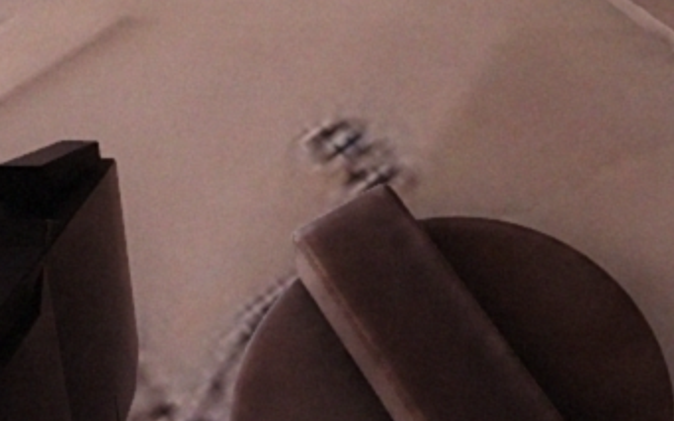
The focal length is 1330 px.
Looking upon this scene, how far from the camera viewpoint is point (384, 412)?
12.3 centimetres

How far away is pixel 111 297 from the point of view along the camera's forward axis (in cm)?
11.3

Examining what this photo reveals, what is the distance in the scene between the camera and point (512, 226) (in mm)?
132

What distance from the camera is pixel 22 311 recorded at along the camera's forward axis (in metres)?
0.10

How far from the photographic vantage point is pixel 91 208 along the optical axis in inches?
4.24
